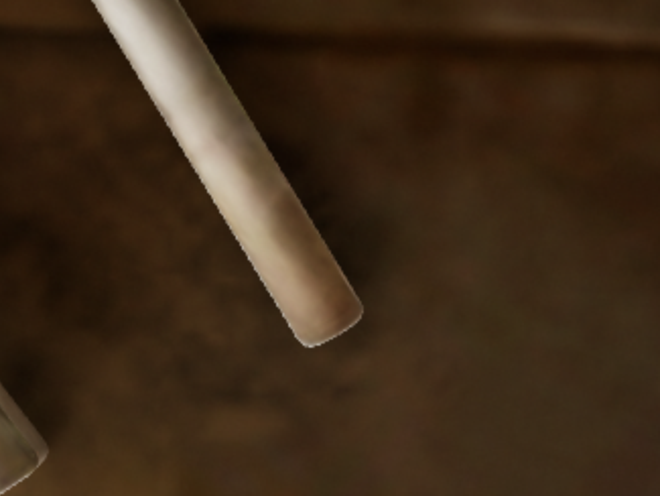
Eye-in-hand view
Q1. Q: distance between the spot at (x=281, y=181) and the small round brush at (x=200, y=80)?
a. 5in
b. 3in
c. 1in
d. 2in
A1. c.

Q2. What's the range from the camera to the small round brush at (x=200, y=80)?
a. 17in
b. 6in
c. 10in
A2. c.

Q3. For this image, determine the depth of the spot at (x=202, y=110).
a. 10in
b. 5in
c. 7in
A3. a.

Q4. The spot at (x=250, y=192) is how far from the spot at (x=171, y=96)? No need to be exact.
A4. 1in

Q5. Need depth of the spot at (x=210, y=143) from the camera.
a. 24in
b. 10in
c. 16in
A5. b.

